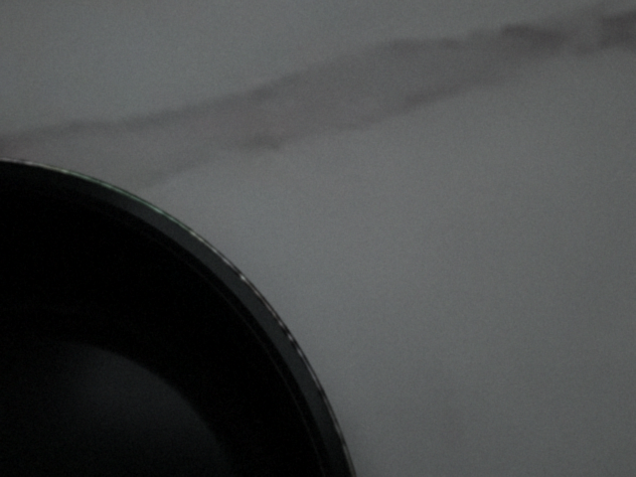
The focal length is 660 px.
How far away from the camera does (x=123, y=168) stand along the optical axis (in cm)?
23.8

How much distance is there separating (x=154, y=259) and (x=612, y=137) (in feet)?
0.575

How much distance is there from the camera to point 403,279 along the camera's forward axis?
0.226 m

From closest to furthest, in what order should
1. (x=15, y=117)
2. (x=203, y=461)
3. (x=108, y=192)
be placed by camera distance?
(x=108, y=192) < (x=203, y=461) < (x=15, y=117)

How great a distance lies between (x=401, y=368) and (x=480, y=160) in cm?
8.3

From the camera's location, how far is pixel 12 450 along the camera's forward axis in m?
0.201

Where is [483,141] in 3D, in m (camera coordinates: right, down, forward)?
(0.062, -0.036, 0.245)

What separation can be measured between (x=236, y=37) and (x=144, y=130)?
5.3 centimetres

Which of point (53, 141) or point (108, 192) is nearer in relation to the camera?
point (108, 192)

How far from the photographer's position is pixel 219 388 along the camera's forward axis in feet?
0.679

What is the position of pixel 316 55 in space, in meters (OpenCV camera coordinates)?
(-0.001, -0.071, 0.257)

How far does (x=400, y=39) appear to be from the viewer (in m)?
0.260

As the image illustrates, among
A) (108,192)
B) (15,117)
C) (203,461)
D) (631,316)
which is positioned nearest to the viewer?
(108,192)

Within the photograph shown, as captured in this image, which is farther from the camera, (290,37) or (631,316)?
(290,37)

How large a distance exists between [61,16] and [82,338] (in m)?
0.131

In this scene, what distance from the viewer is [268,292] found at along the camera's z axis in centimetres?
22.4

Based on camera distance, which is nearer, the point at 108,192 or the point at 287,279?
the point at 108,192

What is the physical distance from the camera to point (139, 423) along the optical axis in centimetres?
20.5

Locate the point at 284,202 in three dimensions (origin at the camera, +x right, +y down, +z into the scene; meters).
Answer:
(-0.012, -0.013, 0.235)

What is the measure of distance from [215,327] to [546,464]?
0.112 m

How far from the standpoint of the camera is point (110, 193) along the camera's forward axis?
152 millimetres

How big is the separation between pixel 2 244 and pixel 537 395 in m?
0.172

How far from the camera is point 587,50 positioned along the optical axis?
0.853ft
